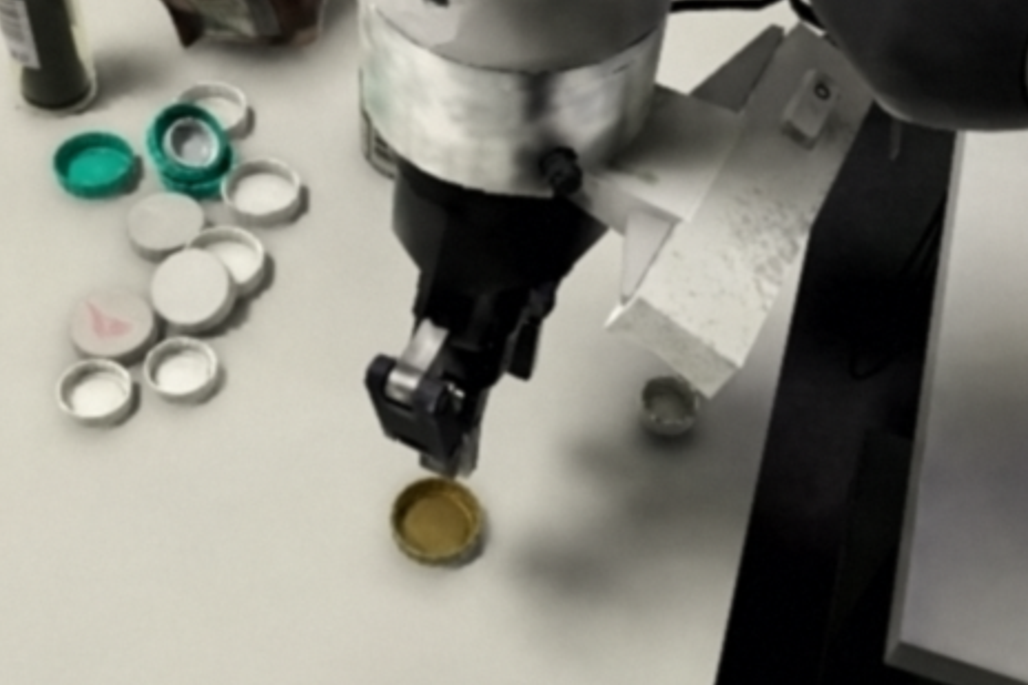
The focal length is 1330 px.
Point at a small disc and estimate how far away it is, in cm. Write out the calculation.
Position in the image: (430, 539)
Edge pixels: (389, 522), (482, 522)
Apparent size = 482 - 389 = 93 px
Actual size ≈ 4.2 cm
Depth = focal length × actual size / apparent size = 1330 × 4.2 / 93 = 60.1 cm
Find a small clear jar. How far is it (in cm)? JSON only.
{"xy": [27, 5], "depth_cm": 67.1}
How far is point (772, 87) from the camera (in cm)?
41.2
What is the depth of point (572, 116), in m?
0.36
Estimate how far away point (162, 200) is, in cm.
68.6
